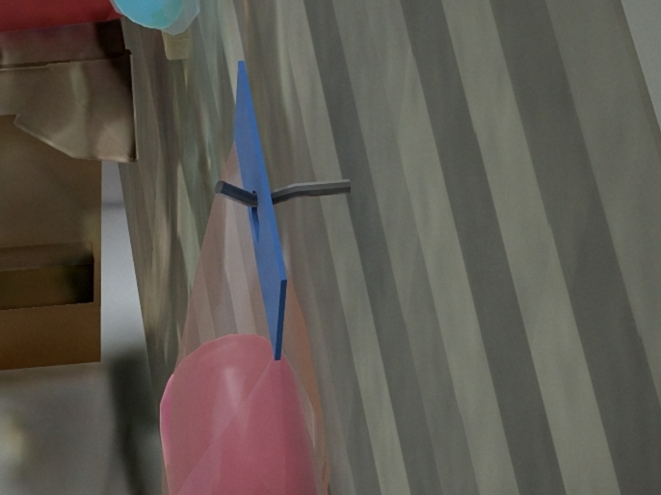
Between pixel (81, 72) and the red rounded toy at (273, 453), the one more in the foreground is the red rounded toy at (273, 453).
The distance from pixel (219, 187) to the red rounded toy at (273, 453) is ten centimetres.
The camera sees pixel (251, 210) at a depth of one hundred five centimetres.
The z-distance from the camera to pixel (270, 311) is one hundred three centimetres.
